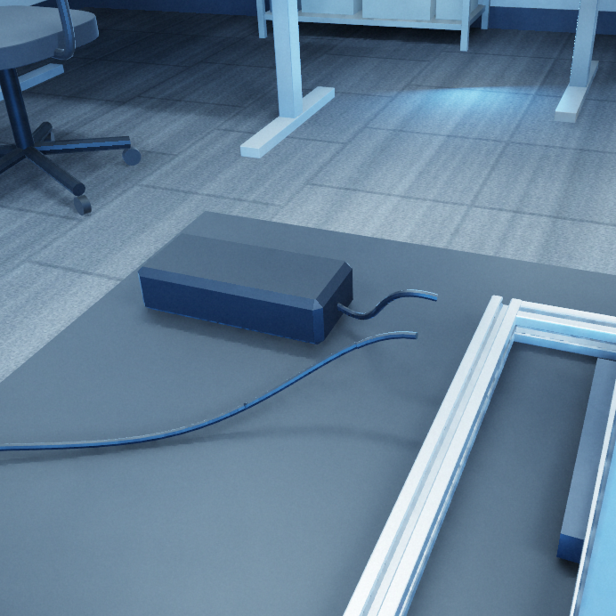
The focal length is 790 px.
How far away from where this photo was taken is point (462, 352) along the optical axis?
501 mm

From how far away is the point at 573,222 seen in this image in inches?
81.29

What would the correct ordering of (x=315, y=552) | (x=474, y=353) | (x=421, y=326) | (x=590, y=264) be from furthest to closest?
(x=590, y=264) → (x=421, y=326) → (x=474, y=353) → (x=315, y=552)

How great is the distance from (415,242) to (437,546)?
5.501 feet

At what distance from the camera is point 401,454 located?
1.398 feet

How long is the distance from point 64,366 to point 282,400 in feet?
0.487

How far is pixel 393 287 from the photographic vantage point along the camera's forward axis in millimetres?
571

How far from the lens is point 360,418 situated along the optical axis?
0.452 m

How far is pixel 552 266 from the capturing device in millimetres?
584

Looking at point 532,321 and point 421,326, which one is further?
point 421,326

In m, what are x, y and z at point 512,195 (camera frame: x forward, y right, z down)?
(2.218, 0.577, -0.318)

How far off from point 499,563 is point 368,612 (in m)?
0.073

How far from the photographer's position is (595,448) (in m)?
0.398

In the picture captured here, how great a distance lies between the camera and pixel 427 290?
56.5cm

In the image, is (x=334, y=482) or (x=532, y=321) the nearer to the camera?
(x=334, y=482)

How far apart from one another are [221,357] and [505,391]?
17.9 cm

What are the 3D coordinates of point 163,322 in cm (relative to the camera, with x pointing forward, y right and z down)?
(54.6, -10.0, 1.0)

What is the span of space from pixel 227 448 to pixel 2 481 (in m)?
0.121

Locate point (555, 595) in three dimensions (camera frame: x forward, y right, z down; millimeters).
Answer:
(347, 109, 127)

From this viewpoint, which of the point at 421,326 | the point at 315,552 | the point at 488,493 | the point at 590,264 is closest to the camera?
the point at 315,552

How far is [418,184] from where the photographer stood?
2.310m

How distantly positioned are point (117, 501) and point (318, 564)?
0.112 m

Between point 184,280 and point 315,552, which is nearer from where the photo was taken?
point 315,552
